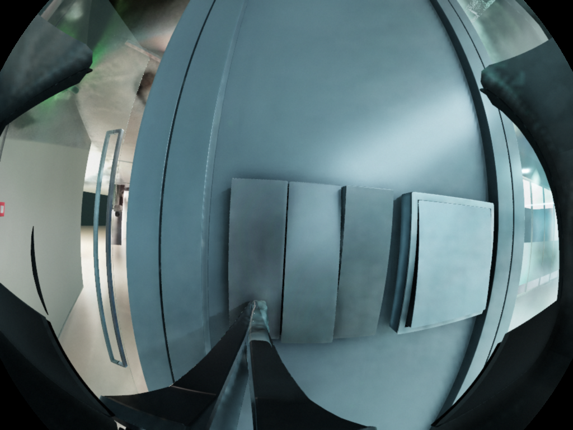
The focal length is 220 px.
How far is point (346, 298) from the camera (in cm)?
10.9
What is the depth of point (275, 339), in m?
0.116
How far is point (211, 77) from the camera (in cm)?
10.9
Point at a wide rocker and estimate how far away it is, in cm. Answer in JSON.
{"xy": [448, 243], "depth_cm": 10.9}
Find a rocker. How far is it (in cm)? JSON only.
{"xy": [251, 204], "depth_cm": 10.6}
